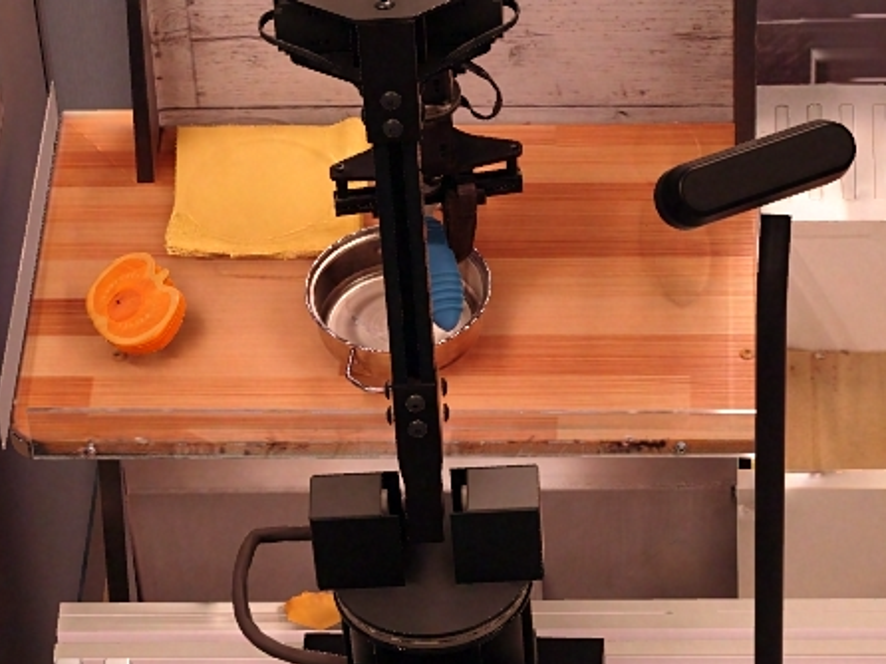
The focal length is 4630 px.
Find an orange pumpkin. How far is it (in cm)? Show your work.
Pixel: (118, 309)
Opposite edges: (104, 337), (169, 272)
Apparent size = √((169 - 104)² + (337 - 272)²) = 92 px
Physical size ≈ 4.9 cm
Distance from the camera = focal length · physical size / apparent size = 4630 · 4.9 / 92 = 246.6 cm
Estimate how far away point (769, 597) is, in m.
2.161
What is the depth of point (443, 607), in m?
2.181
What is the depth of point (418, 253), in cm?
209.1
